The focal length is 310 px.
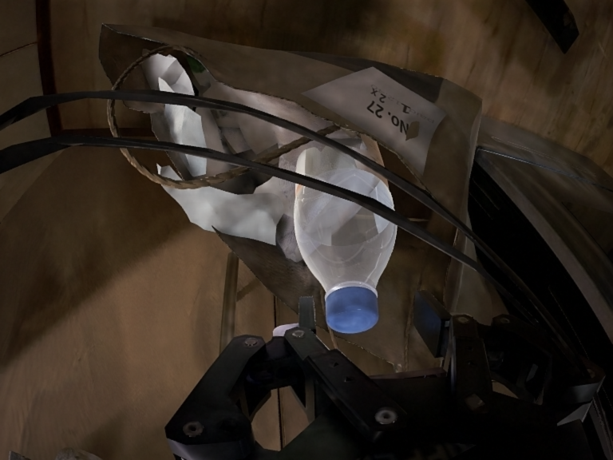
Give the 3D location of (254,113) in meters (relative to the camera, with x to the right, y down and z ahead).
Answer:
(-0.017, -0.038, 0.095)

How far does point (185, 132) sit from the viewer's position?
21.1 cm

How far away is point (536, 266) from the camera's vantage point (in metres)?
0.319

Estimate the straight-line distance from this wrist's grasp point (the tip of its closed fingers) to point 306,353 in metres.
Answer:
0.072

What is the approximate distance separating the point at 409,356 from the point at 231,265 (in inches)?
7.32

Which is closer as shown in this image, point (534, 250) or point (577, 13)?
point (534, 250)

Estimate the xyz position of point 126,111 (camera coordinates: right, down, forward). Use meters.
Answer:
(-0.403, -0.266, 0.587)

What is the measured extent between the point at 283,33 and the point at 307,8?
70 millimetres

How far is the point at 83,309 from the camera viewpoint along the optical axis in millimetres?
256

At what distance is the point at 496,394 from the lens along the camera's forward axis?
0.075 metres

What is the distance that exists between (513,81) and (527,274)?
55.9cm

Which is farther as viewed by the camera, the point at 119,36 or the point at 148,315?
the point at 148,315

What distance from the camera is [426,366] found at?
0.240 metres

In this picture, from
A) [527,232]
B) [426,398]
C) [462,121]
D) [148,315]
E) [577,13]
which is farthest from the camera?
[577,13]

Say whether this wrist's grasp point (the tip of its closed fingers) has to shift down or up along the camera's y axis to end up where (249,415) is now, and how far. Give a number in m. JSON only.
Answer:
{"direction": "down", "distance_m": 0.025}

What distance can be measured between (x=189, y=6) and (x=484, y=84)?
0.673 metres

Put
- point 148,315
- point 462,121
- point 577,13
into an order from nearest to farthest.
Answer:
point 148,315
point 462,121
point 577,13

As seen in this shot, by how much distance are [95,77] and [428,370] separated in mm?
762

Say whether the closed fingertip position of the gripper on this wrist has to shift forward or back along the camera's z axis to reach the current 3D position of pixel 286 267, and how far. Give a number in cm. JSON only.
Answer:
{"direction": "forward", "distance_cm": 10.0}

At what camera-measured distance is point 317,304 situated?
0.256 metres

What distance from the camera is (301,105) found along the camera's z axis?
147 millimetres

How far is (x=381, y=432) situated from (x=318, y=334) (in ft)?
0.780

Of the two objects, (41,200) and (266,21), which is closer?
(41,200)

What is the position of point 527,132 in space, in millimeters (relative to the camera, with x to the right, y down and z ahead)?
(610, -270, 687)

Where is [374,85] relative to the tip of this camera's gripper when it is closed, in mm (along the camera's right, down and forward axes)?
(18, -147, 40)

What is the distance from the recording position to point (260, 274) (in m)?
0.242

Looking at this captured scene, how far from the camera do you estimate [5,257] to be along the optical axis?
0.269 metres
